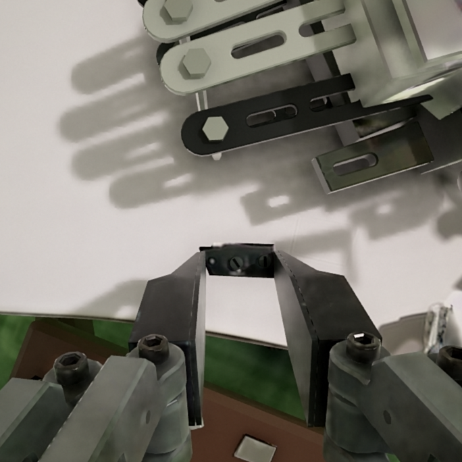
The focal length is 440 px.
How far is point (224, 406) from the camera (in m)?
0.28
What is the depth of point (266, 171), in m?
0.18
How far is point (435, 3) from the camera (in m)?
0.10
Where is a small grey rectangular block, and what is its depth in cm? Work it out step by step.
Position in the image: (259, 452)
Edge pixels: (239, 444), (272, 458)
Size in the image = √((272 - 239)² + (458 - 444)²) = 36 px
Actual size ≈ 2.3 cm
Distance = focal length · actual size / size in the image = 440 · 2.3 / 36 = 28.1 cm
